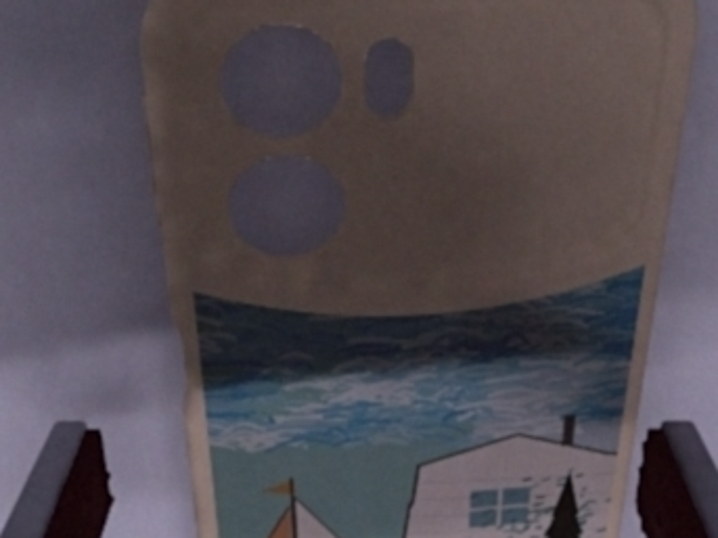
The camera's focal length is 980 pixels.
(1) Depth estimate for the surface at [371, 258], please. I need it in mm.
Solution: Somewhere near 153 mm.
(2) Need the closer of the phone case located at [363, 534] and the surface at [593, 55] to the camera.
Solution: the surface at [593, 55]
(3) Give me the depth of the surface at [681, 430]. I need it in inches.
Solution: Depth: 6.1 in.
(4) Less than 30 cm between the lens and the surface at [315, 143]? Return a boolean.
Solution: True
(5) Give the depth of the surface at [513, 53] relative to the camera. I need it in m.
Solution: The surface at [513, 53] sits about 0.138 m away.
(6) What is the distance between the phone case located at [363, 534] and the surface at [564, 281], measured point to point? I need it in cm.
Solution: My estimate is 6.2 cm.
